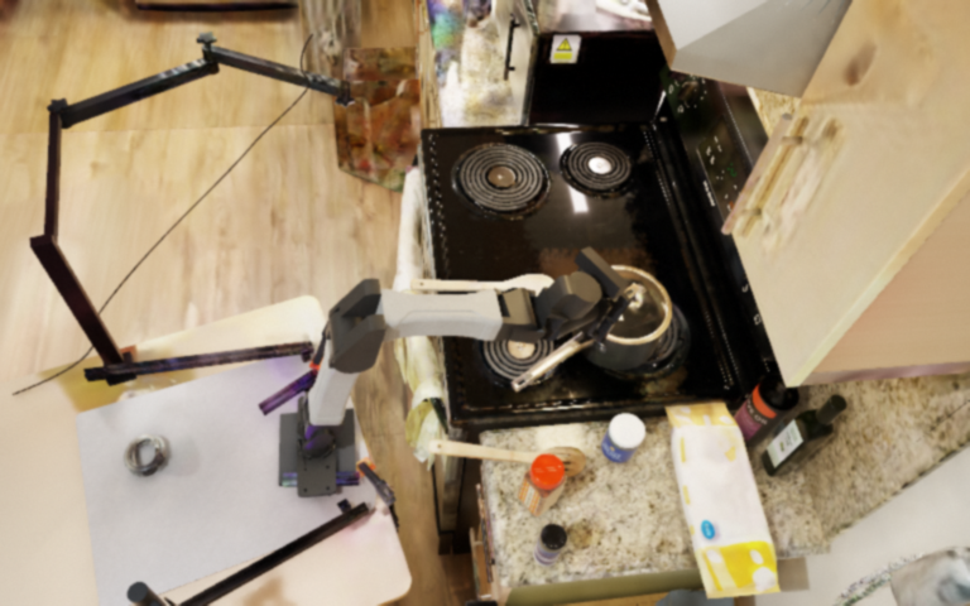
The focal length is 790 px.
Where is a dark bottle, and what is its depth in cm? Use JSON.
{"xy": [771, 413], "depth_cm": 141.5}
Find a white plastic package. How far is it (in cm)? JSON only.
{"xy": [707, 491], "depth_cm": 141.9}
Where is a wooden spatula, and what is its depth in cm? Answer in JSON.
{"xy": [580, 458], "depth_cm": 148.5}
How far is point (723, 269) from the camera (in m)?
1.613
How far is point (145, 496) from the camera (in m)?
1.414
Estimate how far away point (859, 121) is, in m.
0.770
